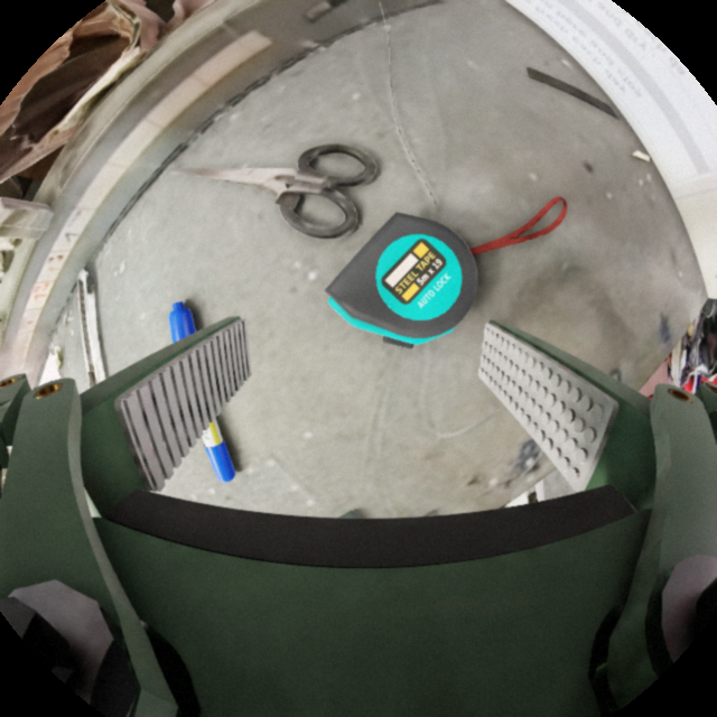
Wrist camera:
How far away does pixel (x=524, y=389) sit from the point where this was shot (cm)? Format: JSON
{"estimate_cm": 7.6}
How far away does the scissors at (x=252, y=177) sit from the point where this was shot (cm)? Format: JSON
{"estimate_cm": 18.5}
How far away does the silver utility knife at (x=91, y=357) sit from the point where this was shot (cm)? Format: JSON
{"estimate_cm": 21.3}
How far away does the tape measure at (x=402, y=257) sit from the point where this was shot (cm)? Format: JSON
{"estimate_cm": 16.0}
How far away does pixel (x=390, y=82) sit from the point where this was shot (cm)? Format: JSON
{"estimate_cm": 16.4}
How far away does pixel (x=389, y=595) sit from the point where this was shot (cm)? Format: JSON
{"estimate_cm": 1.6}
